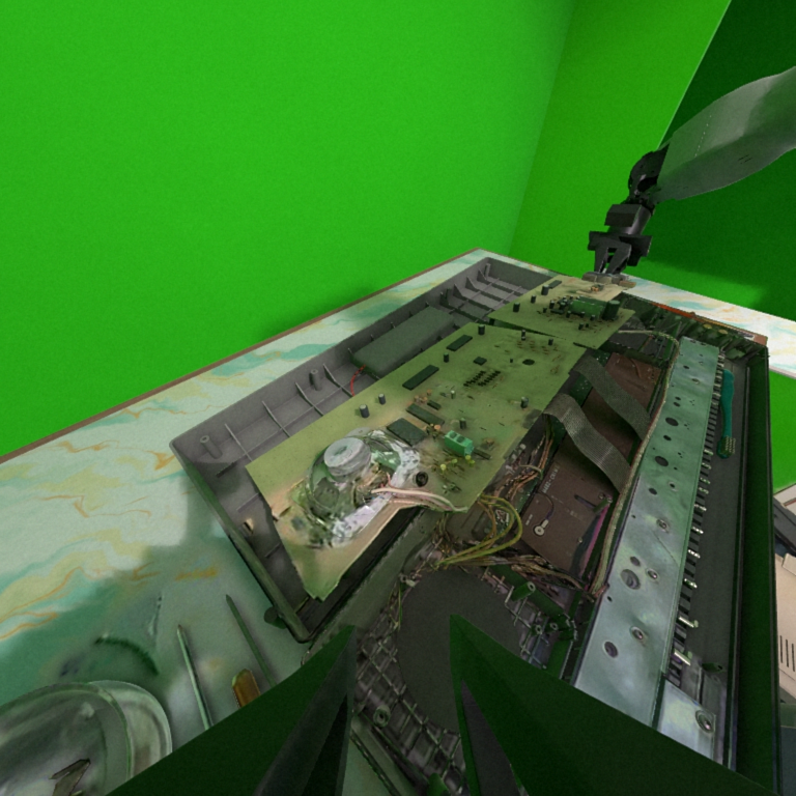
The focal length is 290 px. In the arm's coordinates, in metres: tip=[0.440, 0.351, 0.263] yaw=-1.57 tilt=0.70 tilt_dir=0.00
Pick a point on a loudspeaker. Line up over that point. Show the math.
Loudspeaker: at (361, 467)
Where the gripper would land: (399, 664)
Offset right in the image ≈ -0.032 m
Offset up in the image ≈ 0.118 m
Image right, in the arm's axes = (cos(yaw), sin(yaw)) = (cos(-1.57), sin(-1.57)) = (0.001, -1.000)
Image up, in the arm's axes = (-sin(yaw), cos(yaw)) = (1.000, 0.001)
Move = offset right × image right + offset up × image up = -0.032 × (0.001, -1.000) + 0.118 × (1.000, 0.001) = (0.118, 0.032) m
Goal = tip + move = (0.440, 0.351) + (0.118, 0.032) = (0.558, 0.383) m
Distance to move = √(0.118² + 0.032²) = 0.122 m
Lined up already (within 0.02 m)? 0.122 ≥ 0.02, so no
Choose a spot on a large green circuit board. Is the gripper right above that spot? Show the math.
Large green circuit board: at (475, 410)
Where the gripper would land: (399, 664)
Offset right in the image ≈ 0.082 m
Offset up in the image ≈ 0.199 m
Image right, in the arm's axes = (cos(yaw), sin(yaw)) = (cos(-1.57), sin(-1.57)) = (0.001, -1.000)
Image up, in the arm's axes = (-sin(yaw), cos(yaw)) = (1.000, 0.001)
Move = offset right × image right + offset up × image up = 0.082 × (0.001, -1.000) + 0.199 × (1.000, 0.001) = (0.199, -0.082) m
Goal = tip + move = (0.440, 0.351) + (0.199, -0.082) = (0.639, 0.269) m
Distance to move = √(0.199² + (-0.082)²) = 0.215 m
Lined up (within 0.02 m)? 0.215 ≥ 0.02, so no
